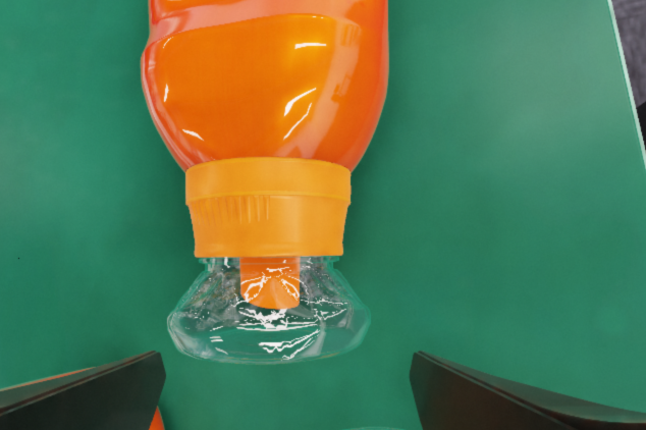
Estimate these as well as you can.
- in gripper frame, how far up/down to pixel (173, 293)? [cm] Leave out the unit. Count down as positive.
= +2.7
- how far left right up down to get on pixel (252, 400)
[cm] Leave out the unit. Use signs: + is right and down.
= [-1.6, +5.4]
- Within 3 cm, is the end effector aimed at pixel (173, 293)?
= No.
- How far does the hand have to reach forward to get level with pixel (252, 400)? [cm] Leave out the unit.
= 2.4
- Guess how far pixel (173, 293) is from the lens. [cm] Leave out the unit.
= 19.0
